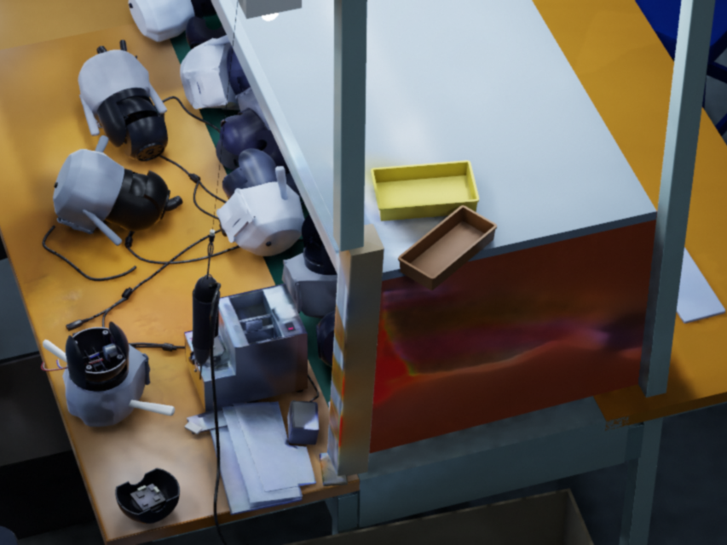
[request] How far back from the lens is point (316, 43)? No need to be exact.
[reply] 4.7 metres
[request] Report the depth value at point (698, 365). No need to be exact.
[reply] 4.8 metres
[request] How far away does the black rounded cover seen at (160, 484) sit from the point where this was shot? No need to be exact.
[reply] 4.5 metres
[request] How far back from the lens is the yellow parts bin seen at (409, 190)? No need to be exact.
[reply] 4.4 metres
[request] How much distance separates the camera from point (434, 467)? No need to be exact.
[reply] 4.6 metres
